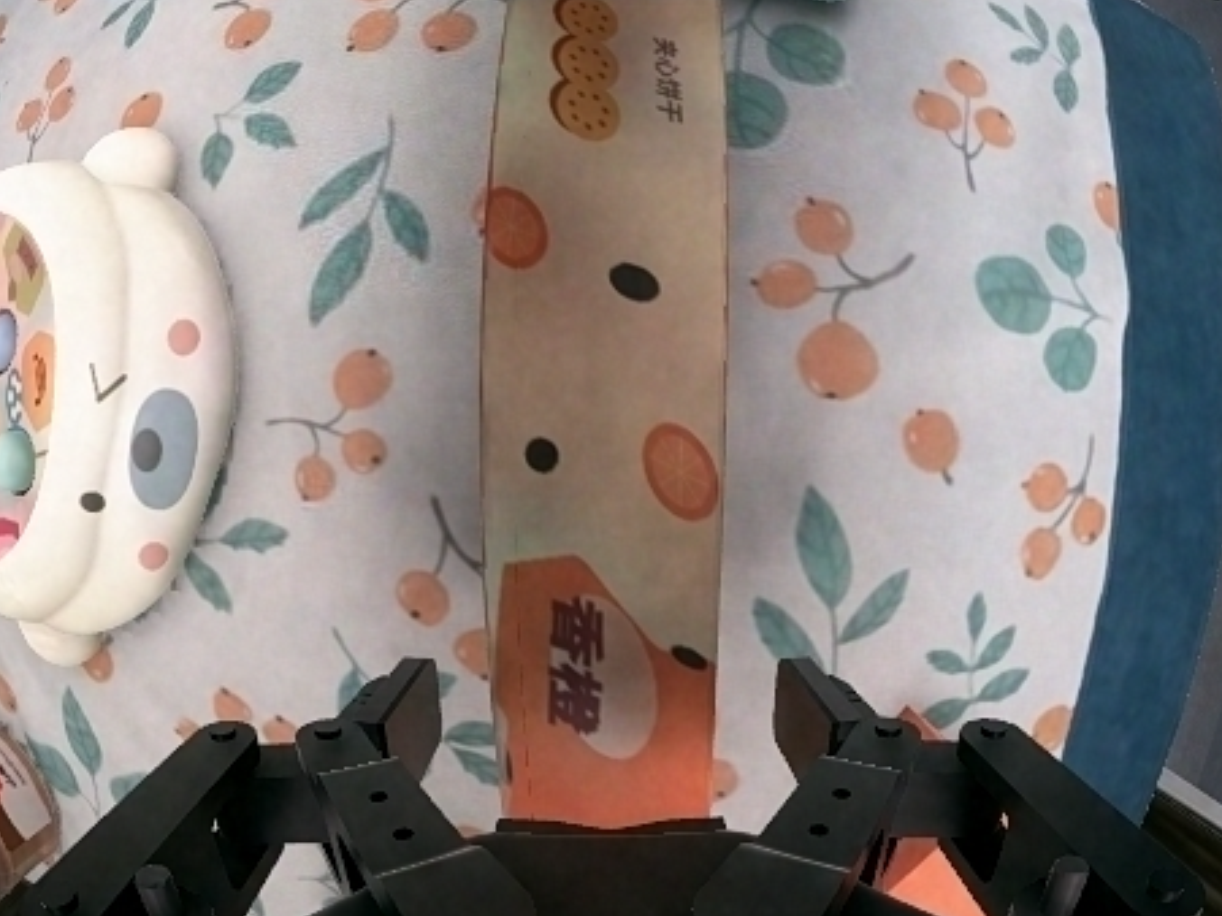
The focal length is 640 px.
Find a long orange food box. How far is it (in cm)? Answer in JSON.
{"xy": [570, 180], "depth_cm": 12.1}
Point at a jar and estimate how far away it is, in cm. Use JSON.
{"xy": [31, 814], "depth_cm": 17.2}
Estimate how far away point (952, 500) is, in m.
0.218
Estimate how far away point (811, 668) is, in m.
0.131
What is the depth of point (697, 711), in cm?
12.7
